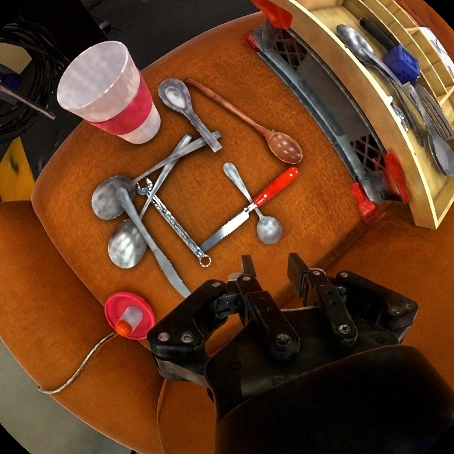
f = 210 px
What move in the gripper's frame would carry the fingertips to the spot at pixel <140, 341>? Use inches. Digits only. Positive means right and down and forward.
(-8.1, 9.3, 4.7)
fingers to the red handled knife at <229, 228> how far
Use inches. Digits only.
5.9
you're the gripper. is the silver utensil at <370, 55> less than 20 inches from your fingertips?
Yes.
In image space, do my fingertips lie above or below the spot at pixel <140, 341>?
Above.
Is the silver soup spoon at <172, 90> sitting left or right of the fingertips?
left
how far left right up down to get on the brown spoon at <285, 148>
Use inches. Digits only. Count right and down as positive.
(2.2, -4.6)
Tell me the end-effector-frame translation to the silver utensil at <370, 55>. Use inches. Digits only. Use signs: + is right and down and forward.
(6.4, -10.2, 2.6)
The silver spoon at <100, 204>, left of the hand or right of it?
left
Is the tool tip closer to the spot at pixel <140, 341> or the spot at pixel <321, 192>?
spot at pixel <321, 192>
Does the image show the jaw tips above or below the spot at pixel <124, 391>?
Above.
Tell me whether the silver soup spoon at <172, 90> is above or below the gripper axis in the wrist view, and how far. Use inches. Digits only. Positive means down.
-8.7
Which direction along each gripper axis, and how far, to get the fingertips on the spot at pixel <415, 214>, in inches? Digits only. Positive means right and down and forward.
(9.4, -1.4, 2.3)
